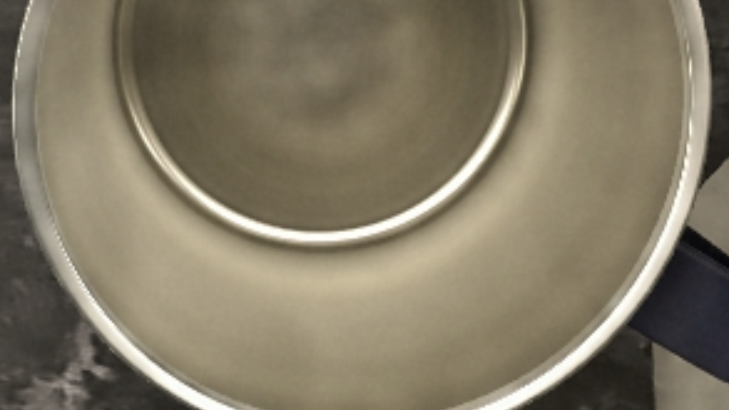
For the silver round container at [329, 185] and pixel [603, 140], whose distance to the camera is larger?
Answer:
The more distant is the silver round container at [329, 185].
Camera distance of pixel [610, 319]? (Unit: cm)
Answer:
Looks like 18.9cm.
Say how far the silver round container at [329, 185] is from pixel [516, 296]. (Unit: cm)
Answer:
That's roughly 5.9cm.
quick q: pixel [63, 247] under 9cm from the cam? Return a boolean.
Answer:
false
